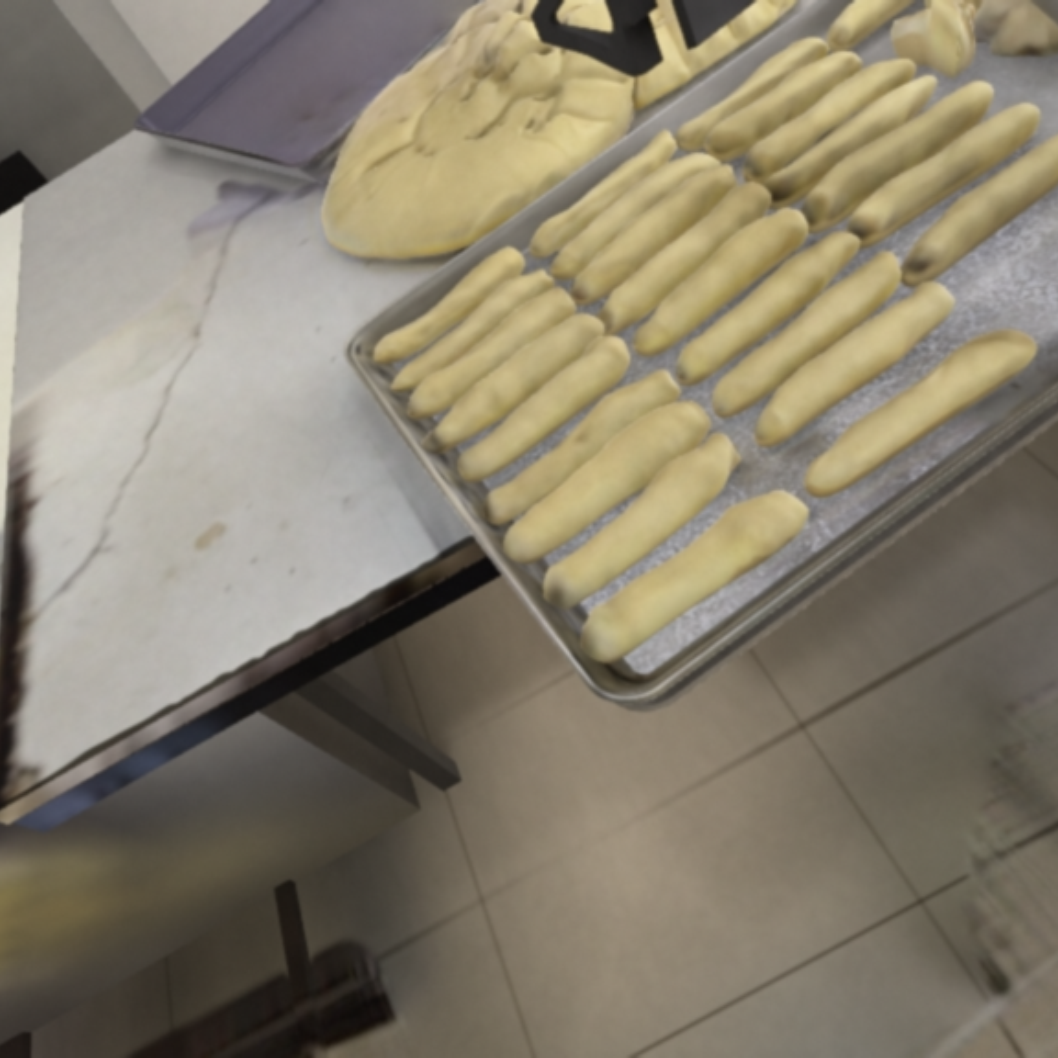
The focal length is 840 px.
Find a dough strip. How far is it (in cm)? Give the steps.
Position in the image: (873, 428)
Edges: (804, 483), (1028, 334)
Size in pixels = sqrt((1028 - 804)**2 + (483 - 334)**2) = 269 px
Physical size ~ 14.6 cm
Distance from the camera = focal length * physical size / size in pixels = 840 * 14.6 / 269 = 45.6 cm
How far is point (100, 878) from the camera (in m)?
1.297
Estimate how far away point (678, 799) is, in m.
1.381
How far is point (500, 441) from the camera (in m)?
0.570
